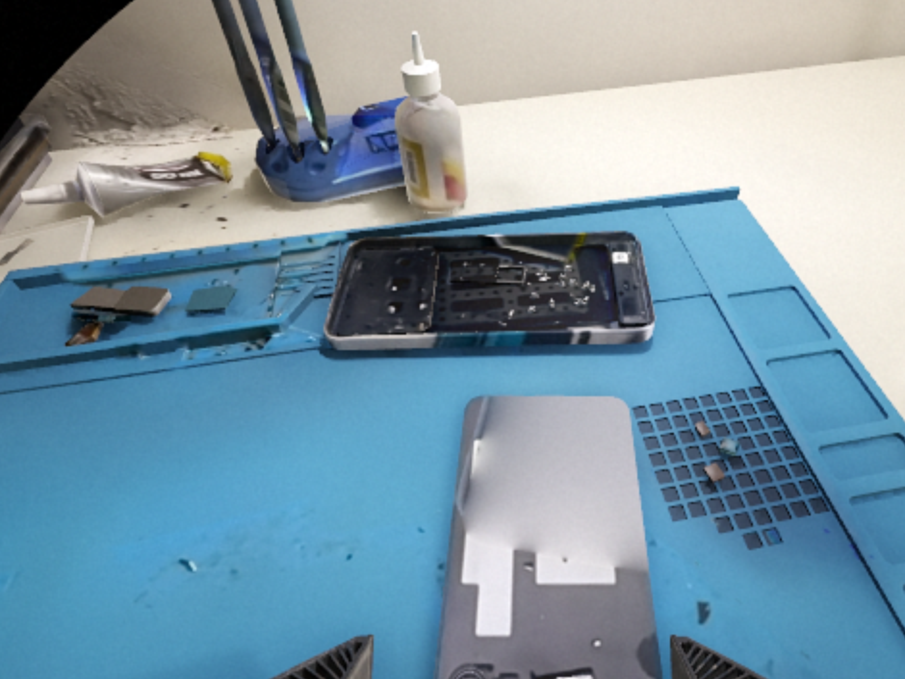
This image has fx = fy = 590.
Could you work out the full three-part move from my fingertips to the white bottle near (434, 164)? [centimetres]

Left by 6.1 cm; up by 20.0 cm; forward by 14.1 cm.

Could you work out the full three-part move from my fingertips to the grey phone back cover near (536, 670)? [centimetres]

Left by 0.2 cm; down by 0.8 cm; forward by 0.7 cm.

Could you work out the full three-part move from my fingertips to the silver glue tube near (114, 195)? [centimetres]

Left by 25.4 cm; up by 18.5 cm; forward by 15.3 cm.

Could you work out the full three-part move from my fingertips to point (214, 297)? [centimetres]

Left by 17.1 cm; up by 12.1 cm; forward by 11.6 cm.

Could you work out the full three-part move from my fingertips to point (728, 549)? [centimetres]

Right by 7.0 cm; up by 2.0 cm; forward by 3.5 cm.

